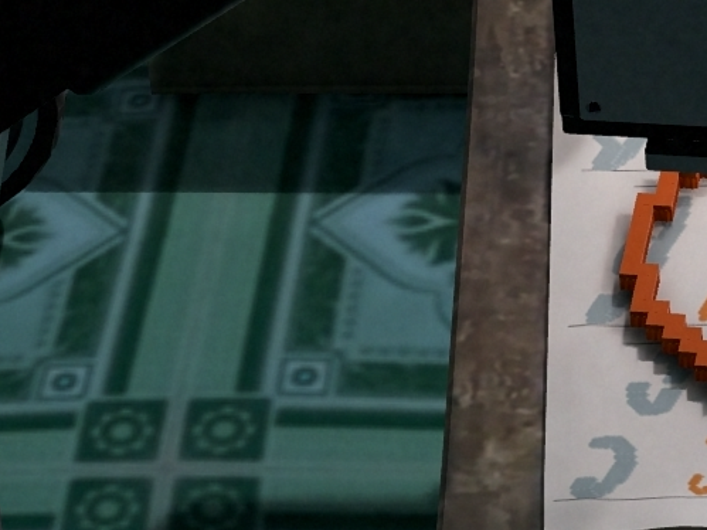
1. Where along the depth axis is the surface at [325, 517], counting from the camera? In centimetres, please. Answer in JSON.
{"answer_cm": 169}
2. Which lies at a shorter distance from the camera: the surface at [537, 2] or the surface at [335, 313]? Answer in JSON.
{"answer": "surface at [537, 2]"}
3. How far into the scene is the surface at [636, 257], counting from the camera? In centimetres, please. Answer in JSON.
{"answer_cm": 131}
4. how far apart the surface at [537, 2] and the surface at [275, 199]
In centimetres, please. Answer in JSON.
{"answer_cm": 43}
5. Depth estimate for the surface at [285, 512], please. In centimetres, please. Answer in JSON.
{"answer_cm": 170}
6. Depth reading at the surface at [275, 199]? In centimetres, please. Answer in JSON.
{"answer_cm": 186}
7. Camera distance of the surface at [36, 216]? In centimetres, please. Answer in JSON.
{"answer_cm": 186}
